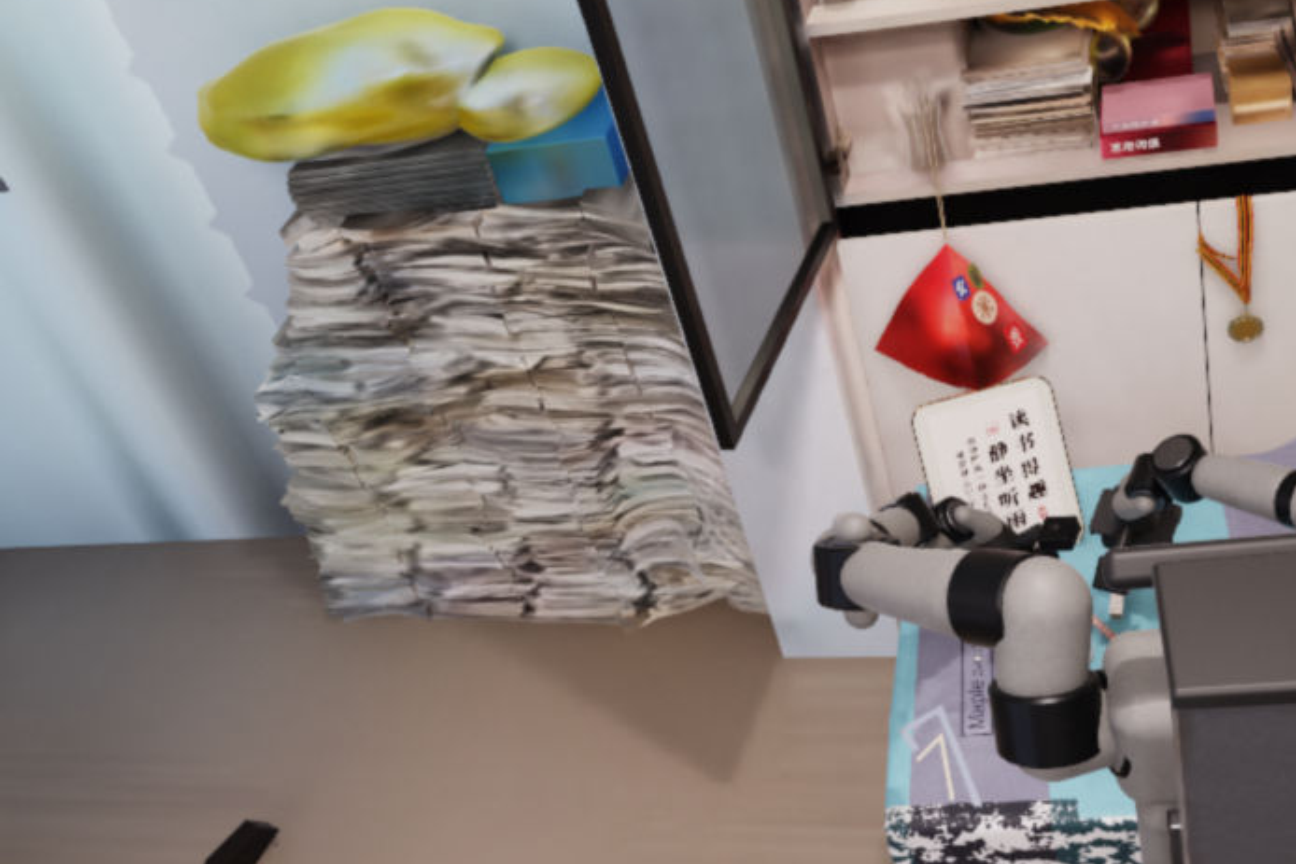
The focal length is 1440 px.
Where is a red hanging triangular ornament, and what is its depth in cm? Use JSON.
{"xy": [986, 344], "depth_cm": 216.2}
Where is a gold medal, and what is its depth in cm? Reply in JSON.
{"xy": [1246, 250], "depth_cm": 204.3}
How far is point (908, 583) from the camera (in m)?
1.32
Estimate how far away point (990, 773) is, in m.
1.76
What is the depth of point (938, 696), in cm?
186.8
